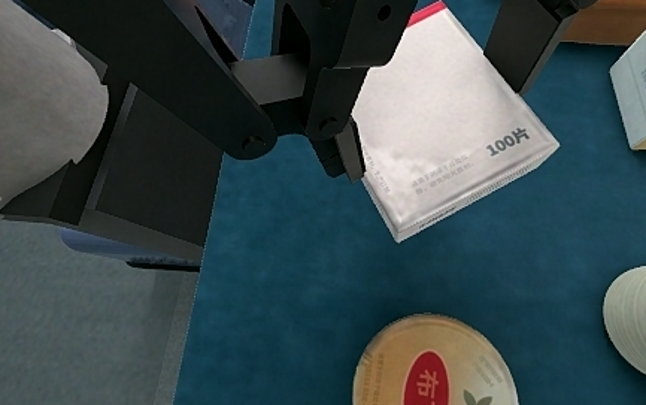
Prompt: What is the depth value of the beige round lidded cup @ 443,372?
Response: ~133 millimeters.

Prompt: Say how much deeper the point at 636,21 sits than the point at 278,112.
Response: ~126 millimeters.

Prompt: Quick one: depth of the point at 634,196?
Response: ~185 millimeters.

Prompt: whats closer to the camera the point at 385,254 or the point at 194,217
Response: The point at 385,254.

